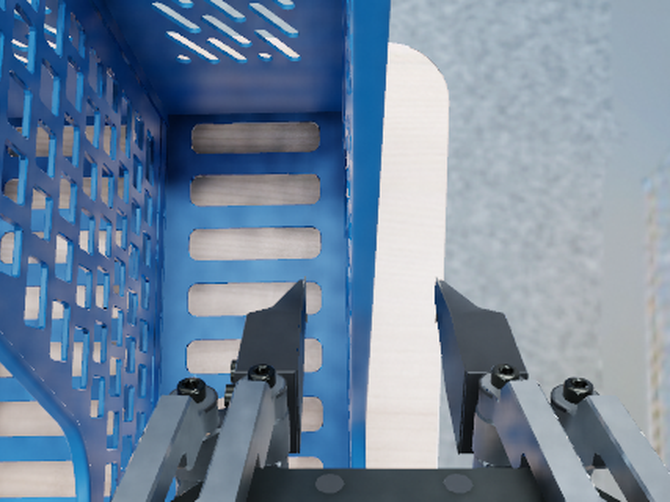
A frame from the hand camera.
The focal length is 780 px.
Give the 3D distance separating the spot at (2, 454) and the spot at (138, 44).
Answer:
Around 17.4cm.
Is it the spot at (101, 35) or the spot at (33, 323) that's farther from the camera?
Answer:
The spot at (33, 323).
Which is further off, the spot at (584, 389) or the spot at (138, 44)?
Answer:
The spot at (138, 44).
Check whether the distance from the camera to the spot at (151, 132) is below 80cm.
Answer:
Yep.
What's the distance to the spot at (2, 454) from the camera position?
Answer:
Around 31.9cm.
